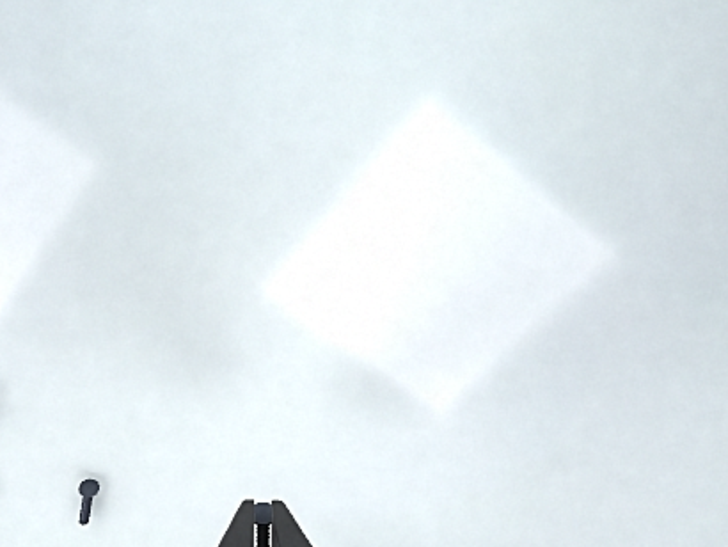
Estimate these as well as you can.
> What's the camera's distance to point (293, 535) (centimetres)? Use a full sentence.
The camera is separated from point (293, 535) by 12.1 cm.
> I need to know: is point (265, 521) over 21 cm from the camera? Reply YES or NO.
NO.
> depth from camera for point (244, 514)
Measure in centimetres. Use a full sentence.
Point (244, 514) sits 13.0 cm from the camera.
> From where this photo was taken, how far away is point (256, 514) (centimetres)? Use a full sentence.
Point (256, 514) appears at a camera distance of 13.8 cm.
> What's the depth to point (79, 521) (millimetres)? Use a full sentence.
Seen from the camera, point (79, 521) lies at a depth of 180 mm.
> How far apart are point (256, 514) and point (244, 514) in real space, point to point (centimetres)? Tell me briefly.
Straight-line distance, point (256, 514) to point (244, 514): 0.9 cm.
